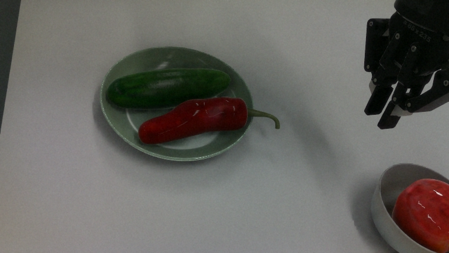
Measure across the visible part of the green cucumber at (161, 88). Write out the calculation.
Physical size ≈ 16.4 cm
Edges: (107, 94), (230, 82)
Size in pixels = √((230 − 107)² + (94 − 82)²) = 124 px
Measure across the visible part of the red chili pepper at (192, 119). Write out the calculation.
Physical size ≈ 15.1 cm
Edges: (139, 126), (259, 111)
Size in pixels = √((259 − 139)² + (126 − 111)²) = 121 px
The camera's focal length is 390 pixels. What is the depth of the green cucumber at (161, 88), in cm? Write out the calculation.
Depth = focal length × physical size ÷ size in pixels = 390 × 16.4 ÷ 124 = 51.6 cm
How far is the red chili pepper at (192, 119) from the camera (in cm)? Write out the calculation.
Depth = focal length × physical size ÷ size in pixels = 390 × 15.1 ÷ 121 = 48.7 cm
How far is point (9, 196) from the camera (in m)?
0.400
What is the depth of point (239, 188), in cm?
46.5
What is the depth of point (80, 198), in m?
0.415
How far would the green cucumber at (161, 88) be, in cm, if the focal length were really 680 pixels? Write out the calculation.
Depth = focal length × physical size ÷ size in pixels = 680 × 16.4 ÷ 124 = 89.9 cm
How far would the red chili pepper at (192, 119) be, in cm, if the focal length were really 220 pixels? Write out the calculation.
Depth = focal length × physical size ÷ size in pixels = 220 × 15.1 ÷ 121 = 27.5 cm
